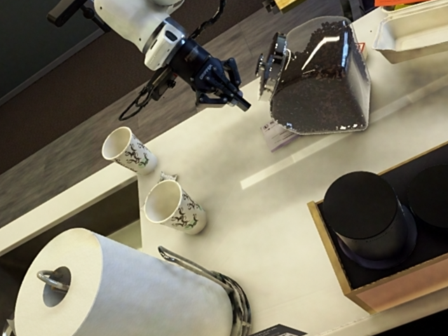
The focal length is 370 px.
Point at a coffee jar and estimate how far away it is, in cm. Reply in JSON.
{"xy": [327, 77], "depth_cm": 57.6}
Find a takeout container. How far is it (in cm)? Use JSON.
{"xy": [396, 40], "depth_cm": 74.5}
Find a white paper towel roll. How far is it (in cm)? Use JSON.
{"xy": [107, 277], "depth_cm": 39.7}
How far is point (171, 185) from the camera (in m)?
0.729
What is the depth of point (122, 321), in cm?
40.9
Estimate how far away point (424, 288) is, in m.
0.442
